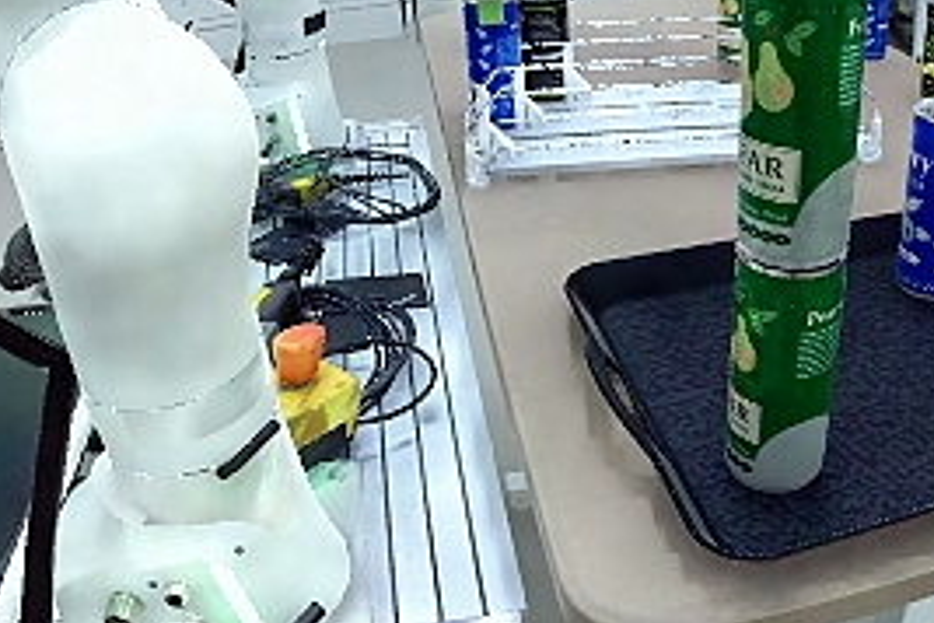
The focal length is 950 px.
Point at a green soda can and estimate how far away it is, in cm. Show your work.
Pixel: (795, 411)
Edge pixels: (731, 366), (835, 371)
Size in the image = √((835 − 731)² + (371 − 366)²) = 104 px
Physical size ≈ 5.0 cm
Distance from the camera = focal length × physical size ÷ size in the image = 950 × 5.0 ÷ 104 = 45.7 cm
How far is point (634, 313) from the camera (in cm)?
63.2
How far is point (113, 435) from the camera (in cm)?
46.2
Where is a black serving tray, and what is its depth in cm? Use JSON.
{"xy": [928, 428], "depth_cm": 51.0}
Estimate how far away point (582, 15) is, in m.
1.368
